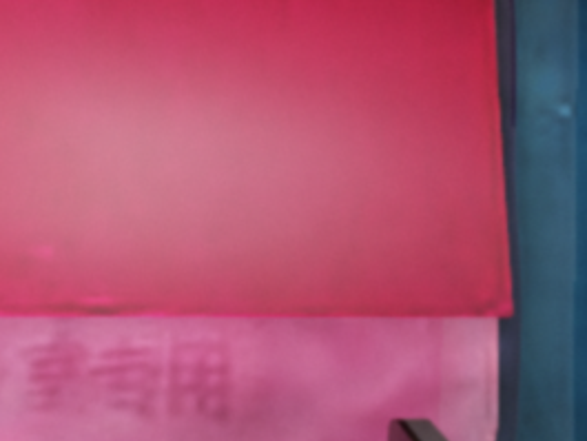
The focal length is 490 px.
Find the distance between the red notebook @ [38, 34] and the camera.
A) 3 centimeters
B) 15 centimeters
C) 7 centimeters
B) 15 centimeters
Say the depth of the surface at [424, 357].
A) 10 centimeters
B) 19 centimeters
B) 19 centimeters
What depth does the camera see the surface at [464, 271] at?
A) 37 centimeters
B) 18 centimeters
B) 18 centimeters
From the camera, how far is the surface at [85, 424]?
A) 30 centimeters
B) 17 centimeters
B) 17 centimeters
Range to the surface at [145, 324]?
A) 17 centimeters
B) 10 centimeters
A) 17 centimeters
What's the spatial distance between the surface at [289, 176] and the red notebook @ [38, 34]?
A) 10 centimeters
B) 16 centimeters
A) 10 centimeters
